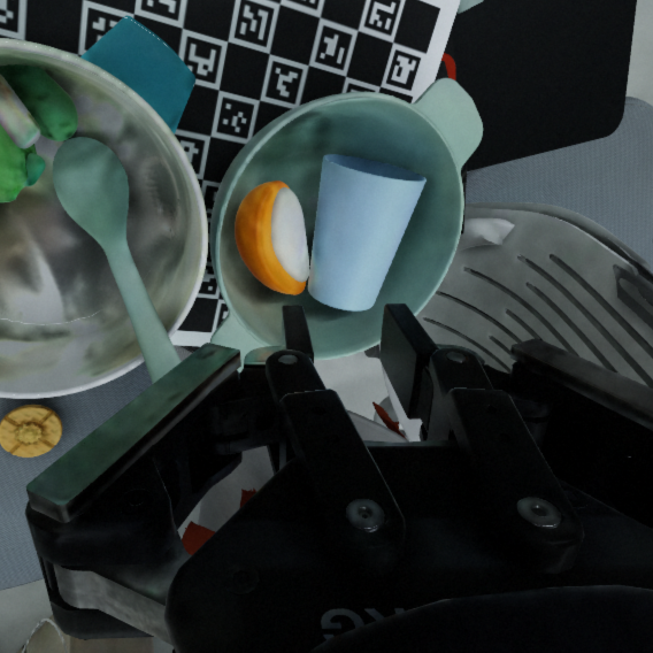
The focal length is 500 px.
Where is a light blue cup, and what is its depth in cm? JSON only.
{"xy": [348, 189], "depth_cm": 21.8}
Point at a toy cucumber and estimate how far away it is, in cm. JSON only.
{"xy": [29, 98], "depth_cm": 19.0}
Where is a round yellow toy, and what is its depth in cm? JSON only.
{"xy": [32, 424], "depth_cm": 61.6}
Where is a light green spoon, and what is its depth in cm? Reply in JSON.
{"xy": [90, 163], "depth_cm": 21.7}
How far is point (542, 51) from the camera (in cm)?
33.5
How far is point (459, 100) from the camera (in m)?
0.209
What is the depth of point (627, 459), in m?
0.107
